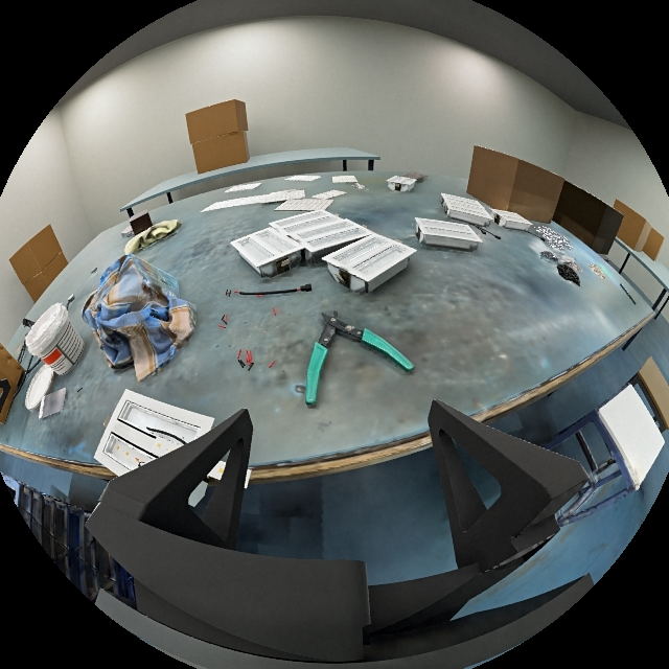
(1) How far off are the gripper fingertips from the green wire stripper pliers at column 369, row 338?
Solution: 222 mm
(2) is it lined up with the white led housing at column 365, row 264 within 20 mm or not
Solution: no
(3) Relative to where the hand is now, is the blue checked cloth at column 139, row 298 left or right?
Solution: left
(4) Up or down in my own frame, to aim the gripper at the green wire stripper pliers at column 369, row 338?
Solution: down
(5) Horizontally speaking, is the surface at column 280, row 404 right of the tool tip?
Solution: no
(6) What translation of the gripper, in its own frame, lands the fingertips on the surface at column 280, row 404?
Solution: 63 mm left, 107 mm down and 130 mm forward
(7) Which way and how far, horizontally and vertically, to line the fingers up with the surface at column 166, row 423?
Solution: 191 mm left and 103 mm down
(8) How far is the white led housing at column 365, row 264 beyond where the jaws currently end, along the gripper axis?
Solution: 338 mm
